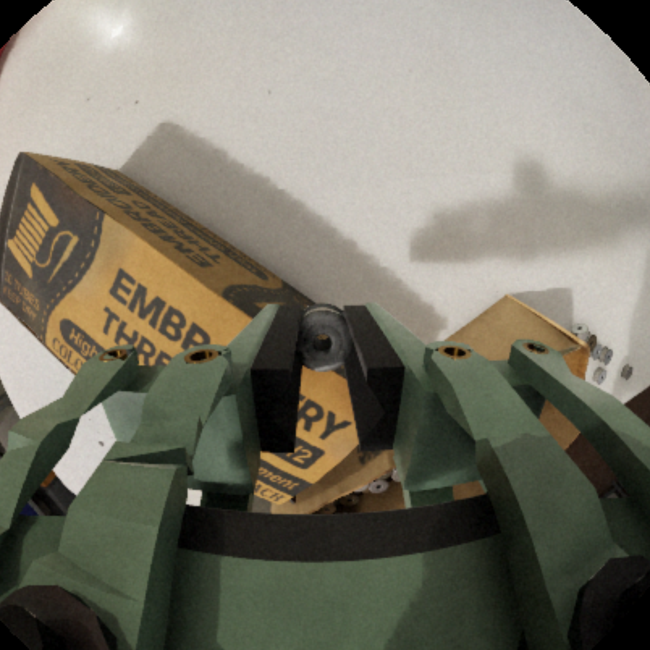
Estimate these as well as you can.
What's the depth of the spot at pixel (x=254, y=68) in this frame, in m? Format: JSON Answer: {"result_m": 0.167}
Of the spot at pixel (x=189, y=379) and the spot at pixel (x=244, y=78), which is a longer way from the camera? Format: JSON Answer: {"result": "spot at pixel (x=244, y=78)"}
Depth to the spot at pixel (x=159, y=455), please. Report lengths in m. Format: JSON Answer: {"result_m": 0.023}
Guess how far the spot at pixel (x=178, y=274) is from the lens. Report lengths in m. Format: JSON Answer: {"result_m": 0.119}
I want to know how far the spot at pixel (x=159, y=455) is from the spot at pixel (x=178, y=274). Report lengths in m. Format: JSON Answer: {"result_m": 0.114}
From this vantage point, how far off is the spot at pixel (x=290, y=185), in m? Format: JSON Answer: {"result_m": 0.201}
